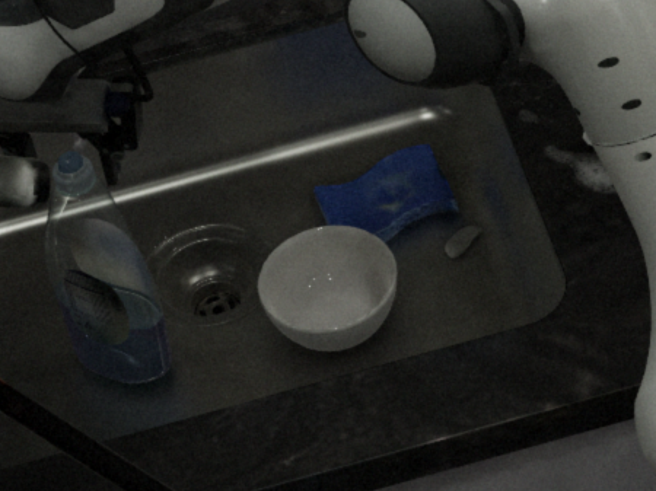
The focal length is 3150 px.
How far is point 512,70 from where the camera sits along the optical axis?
1.930m

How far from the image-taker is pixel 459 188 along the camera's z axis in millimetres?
2753

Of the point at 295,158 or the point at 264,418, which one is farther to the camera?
the point at 295,158

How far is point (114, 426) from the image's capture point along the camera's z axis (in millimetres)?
2633

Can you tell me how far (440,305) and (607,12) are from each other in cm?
80.2

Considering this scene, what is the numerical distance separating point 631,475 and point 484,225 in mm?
324

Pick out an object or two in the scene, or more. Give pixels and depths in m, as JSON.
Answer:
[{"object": "blue kitchen sponge", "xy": [389, 181], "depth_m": 2.744}, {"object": "clear soap bottle", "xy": [127, 306], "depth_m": 2.582}]

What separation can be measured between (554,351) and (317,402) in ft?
0.614

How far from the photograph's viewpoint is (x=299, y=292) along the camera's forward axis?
8.837 ft

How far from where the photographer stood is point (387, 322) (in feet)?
8.749

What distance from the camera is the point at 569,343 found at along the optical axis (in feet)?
7.979

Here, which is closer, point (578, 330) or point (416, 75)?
point (416, 75)

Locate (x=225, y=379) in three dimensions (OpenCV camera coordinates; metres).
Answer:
(-0.086, 0.113, 2.651)

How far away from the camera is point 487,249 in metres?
2.701

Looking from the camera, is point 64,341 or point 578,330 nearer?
point 578,330

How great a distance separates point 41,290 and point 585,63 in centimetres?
93.9

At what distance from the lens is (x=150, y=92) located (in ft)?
7.730

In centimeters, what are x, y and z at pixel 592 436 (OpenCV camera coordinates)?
(20.4, 14.8, 243.8)
